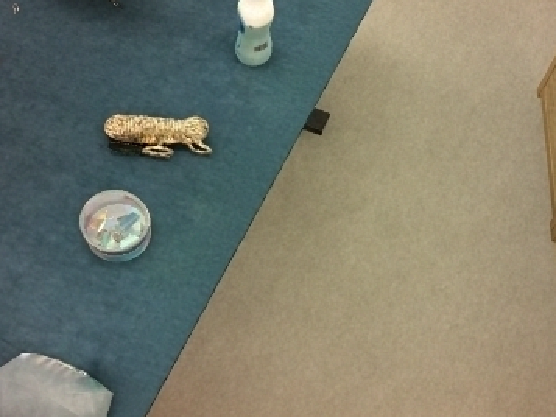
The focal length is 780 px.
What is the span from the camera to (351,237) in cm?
210.2

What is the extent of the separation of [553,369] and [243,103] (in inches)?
43.92

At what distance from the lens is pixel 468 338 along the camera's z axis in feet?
6.489

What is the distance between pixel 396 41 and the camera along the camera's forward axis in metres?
2.422

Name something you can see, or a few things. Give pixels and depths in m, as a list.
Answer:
- whitish package (31,406): 1.111 m
- white bottle (256,24): 1.330 m

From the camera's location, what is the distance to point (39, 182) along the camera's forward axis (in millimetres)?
1310

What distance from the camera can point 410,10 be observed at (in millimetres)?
2484

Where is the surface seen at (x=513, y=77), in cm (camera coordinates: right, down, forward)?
(73.5, -41.2, 237.3)

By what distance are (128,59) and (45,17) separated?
18.2 cm

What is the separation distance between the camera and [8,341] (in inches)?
46.70

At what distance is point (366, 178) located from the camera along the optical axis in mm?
2189

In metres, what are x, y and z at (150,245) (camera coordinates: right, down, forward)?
(-0.202, 0.058, 1.263)

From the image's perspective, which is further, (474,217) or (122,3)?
(474,217)

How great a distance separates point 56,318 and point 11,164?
287 mm

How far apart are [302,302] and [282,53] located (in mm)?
776

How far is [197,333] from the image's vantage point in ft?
6.457

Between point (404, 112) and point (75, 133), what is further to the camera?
point (404, 112)

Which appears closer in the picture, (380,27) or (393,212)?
(393,212)
